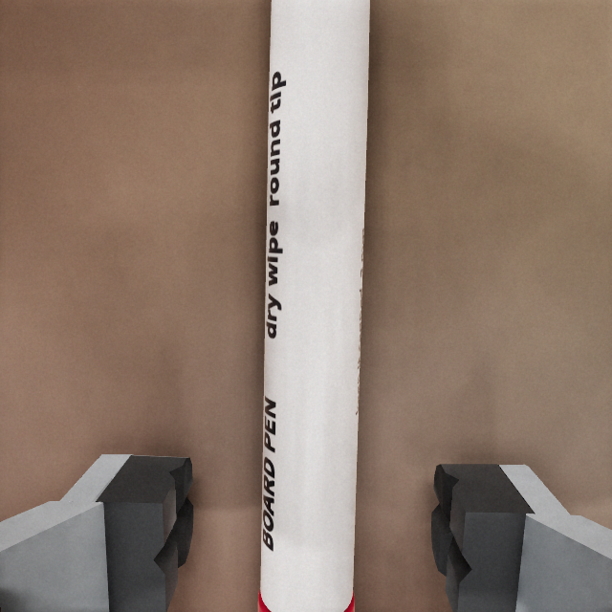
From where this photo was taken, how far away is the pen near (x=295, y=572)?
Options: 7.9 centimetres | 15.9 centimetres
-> 7.9 centimetres
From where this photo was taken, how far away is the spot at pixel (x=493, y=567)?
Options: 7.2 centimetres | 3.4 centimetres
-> 7.2 centimetres
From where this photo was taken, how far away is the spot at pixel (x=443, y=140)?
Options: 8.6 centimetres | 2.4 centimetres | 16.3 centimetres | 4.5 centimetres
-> 8.6 centimetres
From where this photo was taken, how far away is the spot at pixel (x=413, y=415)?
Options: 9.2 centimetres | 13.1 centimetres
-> 9.2 centimetres
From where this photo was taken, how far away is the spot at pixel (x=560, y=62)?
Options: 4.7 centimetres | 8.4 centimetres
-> 8.4 centimetres
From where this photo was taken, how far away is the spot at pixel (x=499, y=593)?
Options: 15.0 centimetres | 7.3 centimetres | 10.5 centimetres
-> 7.3 centimetres
